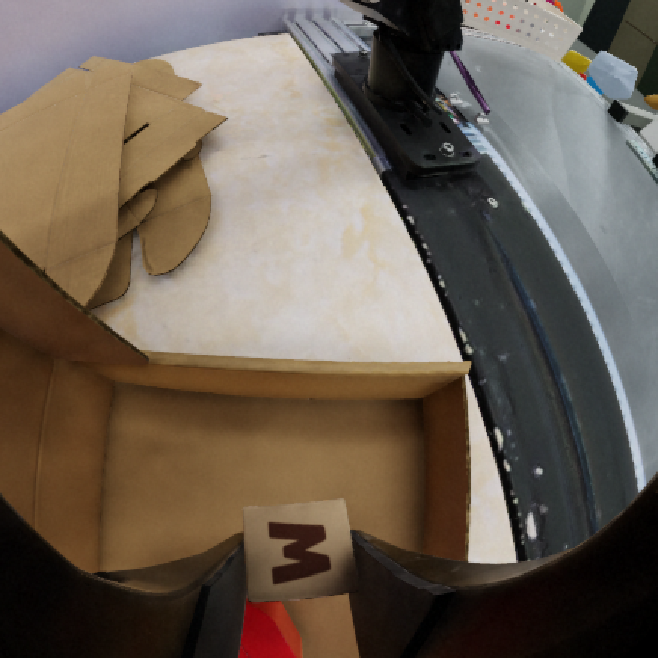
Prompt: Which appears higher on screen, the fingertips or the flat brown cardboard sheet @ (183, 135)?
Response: the flat brown cardboard sheet @ (183, 135)

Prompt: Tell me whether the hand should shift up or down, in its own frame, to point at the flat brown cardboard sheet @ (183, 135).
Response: up

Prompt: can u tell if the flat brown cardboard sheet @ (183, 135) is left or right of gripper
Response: left

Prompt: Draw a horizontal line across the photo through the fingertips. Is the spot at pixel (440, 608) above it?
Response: no

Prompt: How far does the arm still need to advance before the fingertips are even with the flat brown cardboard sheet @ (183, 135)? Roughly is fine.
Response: around 0.19 m

